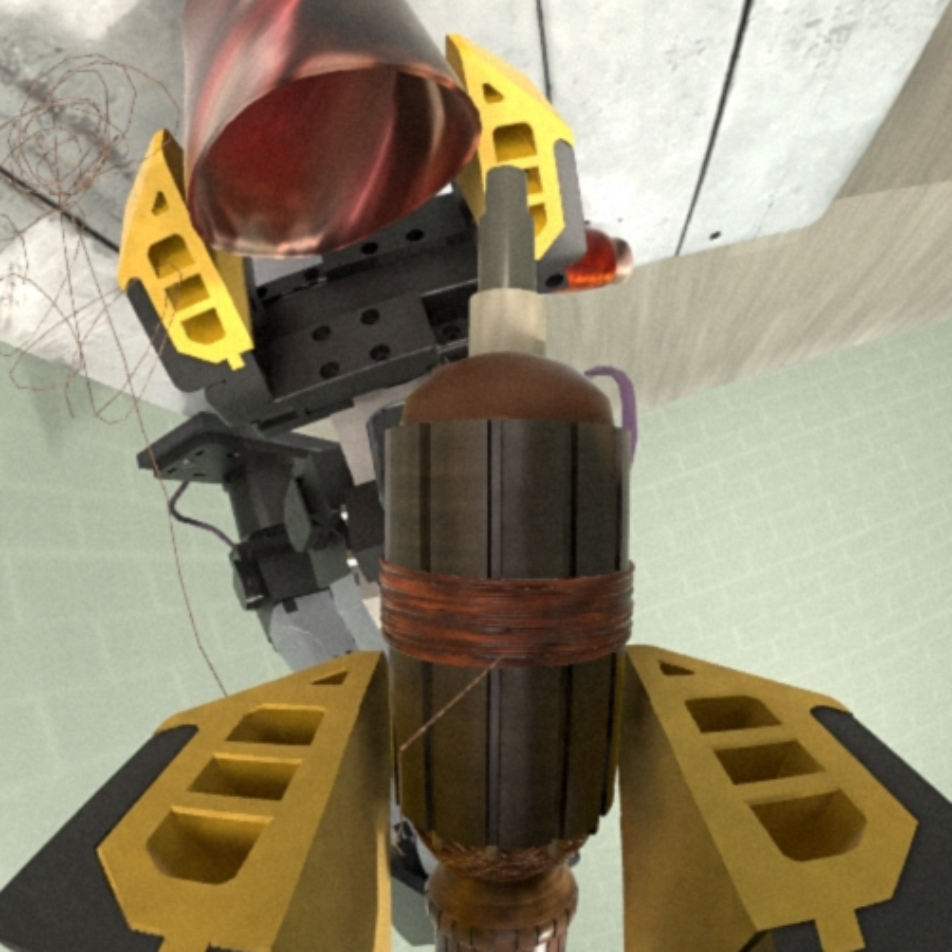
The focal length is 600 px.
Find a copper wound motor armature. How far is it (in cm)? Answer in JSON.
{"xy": [473, 531], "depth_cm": 6.7}
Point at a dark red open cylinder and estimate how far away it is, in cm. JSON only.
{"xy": [296, 93], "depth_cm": 15.2}
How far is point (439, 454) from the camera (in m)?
0.07
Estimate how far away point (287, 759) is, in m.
0.06
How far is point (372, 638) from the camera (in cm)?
30.7
